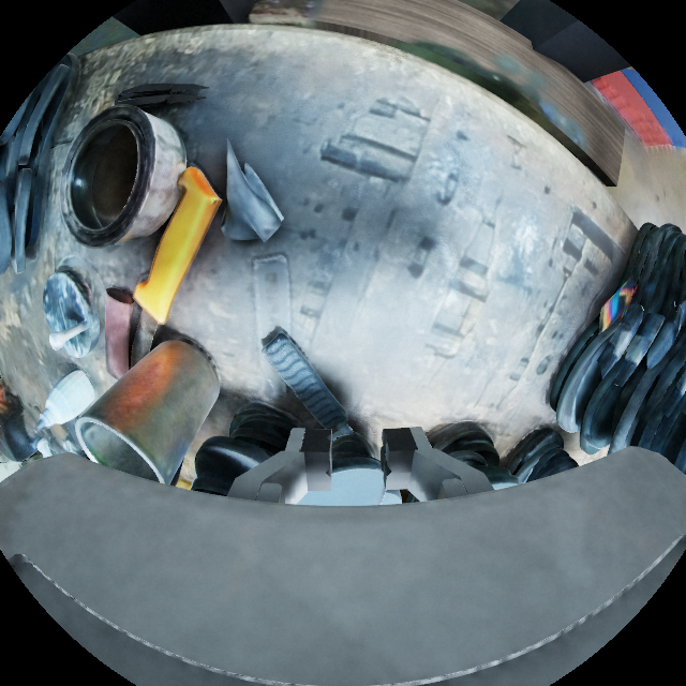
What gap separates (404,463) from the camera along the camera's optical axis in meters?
0.084

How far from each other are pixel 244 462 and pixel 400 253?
0.189 metres

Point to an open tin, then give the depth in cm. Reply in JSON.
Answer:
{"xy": [110, 183], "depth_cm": 14.5}

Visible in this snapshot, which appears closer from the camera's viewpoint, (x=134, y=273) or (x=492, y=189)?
(x=492, y=189)

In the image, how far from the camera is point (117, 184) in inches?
5.77

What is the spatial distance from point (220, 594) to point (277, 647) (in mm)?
13

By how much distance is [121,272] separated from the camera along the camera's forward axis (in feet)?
0.612

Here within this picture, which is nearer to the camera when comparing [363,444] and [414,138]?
[414,138]

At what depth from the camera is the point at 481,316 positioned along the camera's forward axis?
20.6 cm

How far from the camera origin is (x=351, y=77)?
0.427 ft

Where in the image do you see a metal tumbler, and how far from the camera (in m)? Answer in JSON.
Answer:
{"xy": [166, 397], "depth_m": 0.156}

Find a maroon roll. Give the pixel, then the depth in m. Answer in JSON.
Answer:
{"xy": [124, 310], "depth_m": 0.184}

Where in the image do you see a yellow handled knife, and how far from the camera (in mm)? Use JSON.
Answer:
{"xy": [182, 229], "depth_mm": 160}

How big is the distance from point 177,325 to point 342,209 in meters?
0.166

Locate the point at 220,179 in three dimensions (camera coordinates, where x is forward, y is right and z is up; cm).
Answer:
(16.1, -8.9, 11.8)

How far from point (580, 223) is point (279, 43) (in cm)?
29.1

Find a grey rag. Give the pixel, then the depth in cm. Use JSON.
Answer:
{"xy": [243, 194], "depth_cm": 15.7}

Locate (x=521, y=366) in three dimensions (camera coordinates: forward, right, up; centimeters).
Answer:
(22.7, 17.2, -2.2)

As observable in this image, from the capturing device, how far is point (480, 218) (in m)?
0.173

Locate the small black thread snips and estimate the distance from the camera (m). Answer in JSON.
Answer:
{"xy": [147, 102], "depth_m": 0.117}

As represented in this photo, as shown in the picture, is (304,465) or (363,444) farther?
(363,444)

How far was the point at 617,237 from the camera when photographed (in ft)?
0.546

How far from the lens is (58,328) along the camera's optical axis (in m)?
0.190
